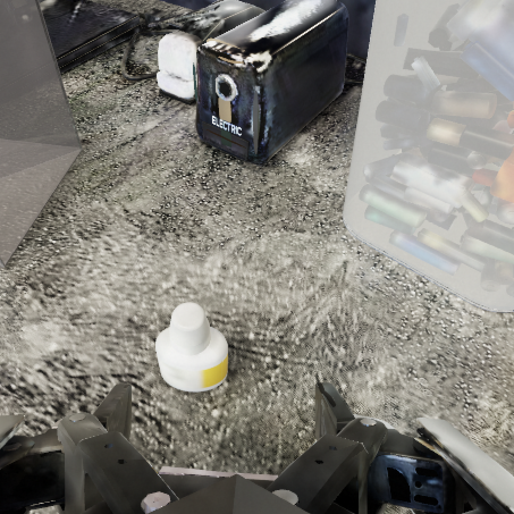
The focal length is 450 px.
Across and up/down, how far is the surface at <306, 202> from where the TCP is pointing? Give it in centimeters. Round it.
7 cm right, then 10 cm up
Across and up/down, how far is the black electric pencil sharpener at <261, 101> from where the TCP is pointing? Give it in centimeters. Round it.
3 cm right, then 18 cm up
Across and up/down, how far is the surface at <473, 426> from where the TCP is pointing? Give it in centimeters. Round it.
15 cm right, then 4 cm down
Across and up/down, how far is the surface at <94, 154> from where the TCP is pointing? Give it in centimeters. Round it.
12 cm left, then 15 cm up
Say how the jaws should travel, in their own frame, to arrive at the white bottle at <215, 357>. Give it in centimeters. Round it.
0 cm left, then 0 cm up, then 6 cm forward
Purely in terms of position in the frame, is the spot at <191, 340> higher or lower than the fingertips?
higher
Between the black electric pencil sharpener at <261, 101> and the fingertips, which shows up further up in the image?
the black electric pencil sharpener at <261, 101>
